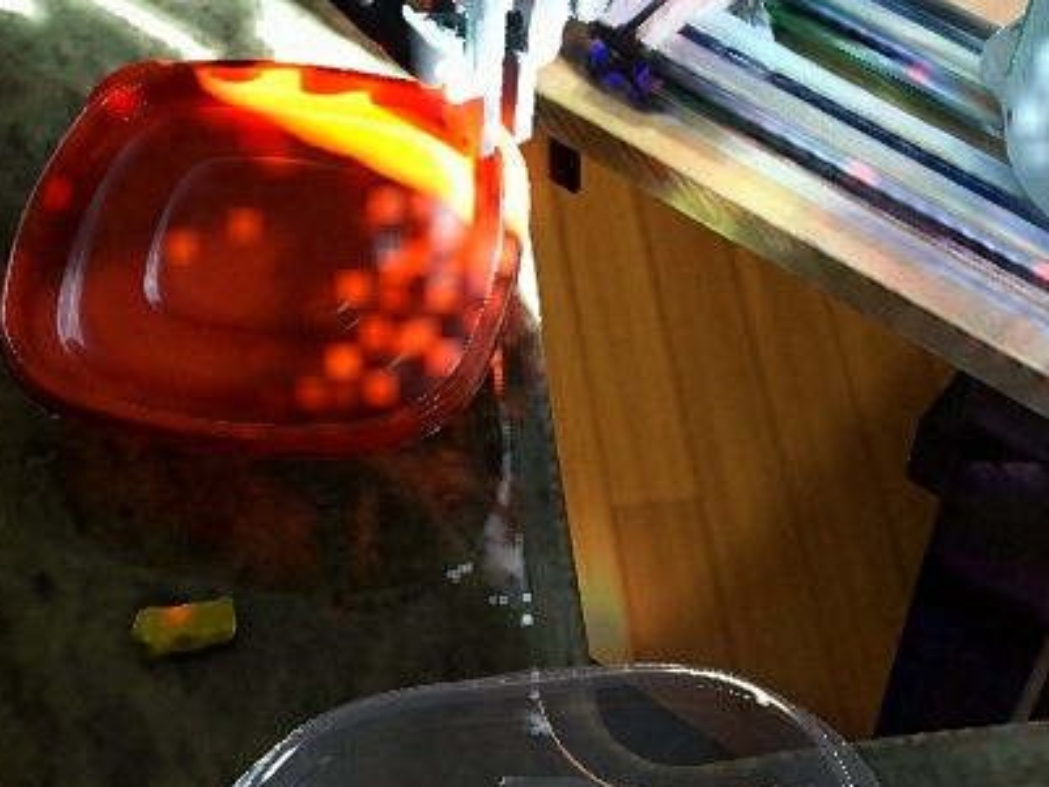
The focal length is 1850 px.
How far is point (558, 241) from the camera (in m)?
1.87
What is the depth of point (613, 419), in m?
1.74
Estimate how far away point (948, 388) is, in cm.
153.4
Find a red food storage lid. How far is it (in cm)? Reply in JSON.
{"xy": [215, 218], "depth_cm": 59.4}
